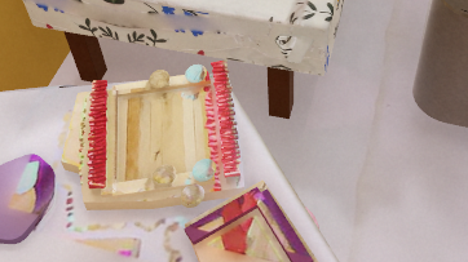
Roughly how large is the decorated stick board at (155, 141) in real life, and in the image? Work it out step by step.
Real size ≈ 15.0 cm
Edge pixels: (62, 155), (237, 129)
Apparent size = √((237 − 62)² + (155 − 129)²) = 177 px
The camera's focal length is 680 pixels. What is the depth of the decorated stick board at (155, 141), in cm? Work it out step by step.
Distance = focal length × real size / apparent size = 680 × 15.0 / 177 = 57.6 cm
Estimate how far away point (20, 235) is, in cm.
52.9
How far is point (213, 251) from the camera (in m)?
0.510
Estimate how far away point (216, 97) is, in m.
0.596
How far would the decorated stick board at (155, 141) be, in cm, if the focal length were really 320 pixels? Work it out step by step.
Distance = focal length × real size / apparent size = 320 × 15.0 / 177 = 27.1 cm
